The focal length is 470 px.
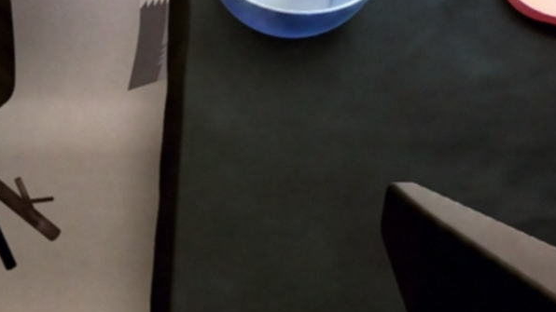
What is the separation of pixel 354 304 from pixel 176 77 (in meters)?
0.23

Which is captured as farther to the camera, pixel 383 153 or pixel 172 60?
pixel 172 60

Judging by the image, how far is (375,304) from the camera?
1.132ft

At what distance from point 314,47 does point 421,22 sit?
0.331ft

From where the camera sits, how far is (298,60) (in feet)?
1.34

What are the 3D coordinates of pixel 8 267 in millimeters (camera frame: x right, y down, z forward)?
(-591, 249, 983)

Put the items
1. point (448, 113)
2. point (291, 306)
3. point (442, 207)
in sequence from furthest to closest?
point (448, 113) → point (291, 306) → point (442, 207)

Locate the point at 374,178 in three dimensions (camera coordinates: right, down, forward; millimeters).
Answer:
(71, 16, 379)

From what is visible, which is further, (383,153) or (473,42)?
(473,42)

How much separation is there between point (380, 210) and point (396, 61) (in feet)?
0.44

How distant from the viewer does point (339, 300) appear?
1.124 ft

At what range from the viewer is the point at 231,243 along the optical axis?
1.134ft

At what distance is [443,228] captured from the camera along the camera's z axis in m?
0.07

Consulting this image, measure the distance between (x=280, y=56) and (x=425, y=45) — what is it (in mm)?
128

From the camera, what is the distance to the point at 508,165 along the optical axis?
398 mm

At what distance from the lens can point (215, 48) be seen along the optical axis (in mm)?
404

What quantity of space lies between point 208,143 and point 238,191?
0.04 m

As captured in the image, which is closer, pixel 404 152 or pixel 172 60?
pixel 404 152

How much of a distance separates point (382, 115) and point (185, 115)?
6.33 inches

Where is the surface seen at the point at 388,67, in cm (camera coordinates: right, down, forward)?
(9.3, -7.7, 41.8)

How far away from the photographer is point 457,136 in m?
0.40

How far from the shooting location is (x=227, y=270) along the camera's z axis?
33.8 cm

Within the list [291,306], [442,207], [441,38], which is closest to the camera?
[442,207]
